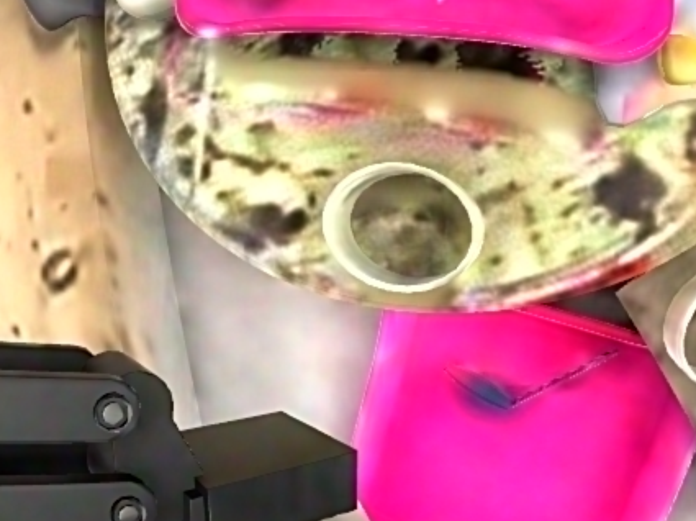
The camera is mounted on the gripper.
Give the depth of the spot at pixel x=167, y=520 relative to the camera. (Unit: mm) Number only.
Answer: 60
What's the distance to the spot at pixel x=605, y=515 from the camera position, in mm? Number only.
Answer: 185
need distance the spot at pixel x=225, y=262 to the spot at pixel x=595, y=156
(Unit: mm) Number only.
Answer: 134
How far away from the viewer does the spot at pixel x=655, y=76 sit, in mm? Number only.
Answer: 123
